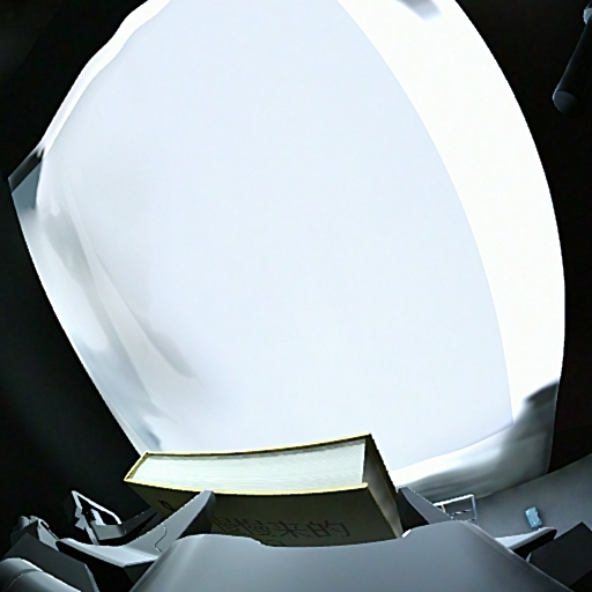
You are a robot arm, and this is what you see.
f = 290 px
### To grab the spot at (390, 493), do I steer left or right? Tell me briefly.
The spot at (390, 493) is positioned to the gripper's right.

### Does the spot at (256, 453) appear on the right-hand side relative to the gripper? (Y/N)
N.

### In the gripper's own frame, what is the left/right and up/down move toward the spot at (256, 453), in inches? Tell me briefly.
Move 1.0 inches to the left and 0.5 inches up.

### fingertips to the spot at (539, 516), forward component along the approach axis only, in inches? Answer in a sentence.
The gripper's remaining advance to be level with the spot at (539, 516) is 3.4 inches.

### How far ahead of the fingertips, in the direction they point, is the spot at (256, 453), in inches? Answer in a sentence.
The forward offset of the spot at (256, 453) from the gripper's fingertips along the gripper's pointing direction is 0.9 inches.

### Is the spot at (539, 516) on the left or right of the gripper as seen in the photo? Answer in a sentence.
Relative to the end effector, the spot at (539, 516) falls on the right.

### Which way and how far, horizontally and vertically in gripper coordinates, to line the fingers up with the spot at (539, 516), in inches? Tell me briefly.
Move 13.0 inches to the right and 8.3 inches down.

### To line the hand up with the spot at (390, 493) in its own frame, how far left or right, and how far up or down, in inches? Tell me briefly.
You'd move 1.8 inches to the right and 0.4 inches down.

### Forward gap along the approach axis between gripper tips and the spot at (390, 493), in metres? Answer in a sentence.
Moving straight along its axis, the tool tip reaches the level of the spot at (390, 493) after 0.013 metres.

